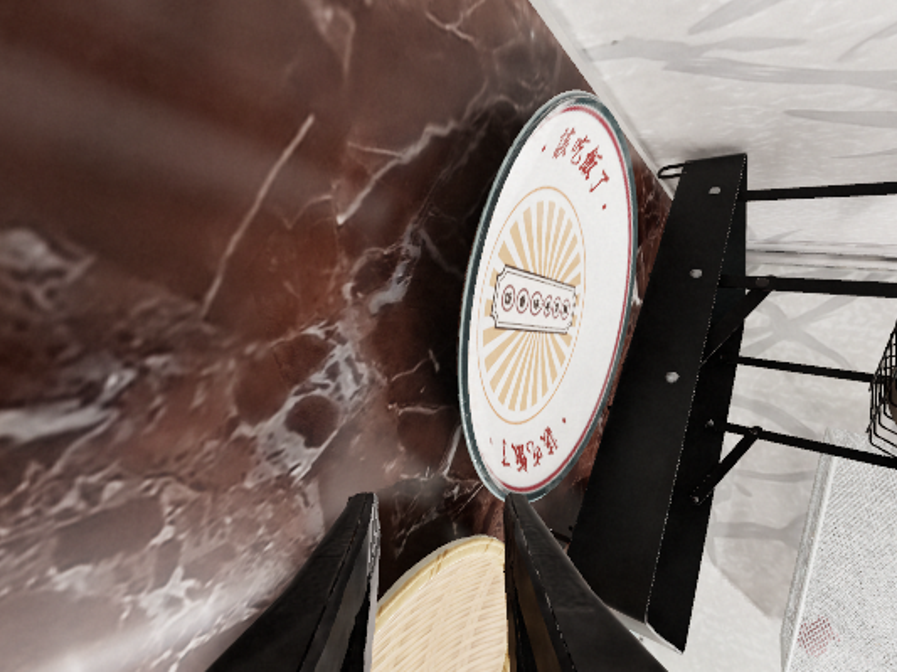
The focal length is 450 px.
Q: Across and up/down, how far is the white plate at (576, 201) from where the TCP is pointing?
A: Approximately 7 cm to the right and 3 cm up.
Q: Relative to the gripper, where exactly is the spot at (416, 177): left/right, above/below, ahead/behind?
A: Approximately 1 cm to the left, 6 cm up and 10 cm forward.
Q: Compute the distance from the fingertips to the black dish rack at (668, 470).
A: Around 24 cm, I'd say.
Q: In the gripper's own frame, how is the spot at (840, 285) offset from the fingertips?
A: The fingertips will meet the spot at (840, 285) after a gripper-frame move of 27 cm to the right, 3 cm down and 22 cm forward.
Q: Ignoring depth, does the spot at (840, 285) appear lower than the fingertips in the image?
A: No.
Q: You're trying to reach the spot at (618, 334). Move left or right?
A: For the spot at (618, 334), it's right.
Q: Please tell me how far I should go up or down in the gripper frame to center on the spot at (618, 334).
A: The up/down move of the end effector in its own frame that lines it up with the spot at (618, 334) is 6 cm down.
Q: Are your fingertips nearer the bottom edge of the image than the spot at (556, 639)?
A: No.
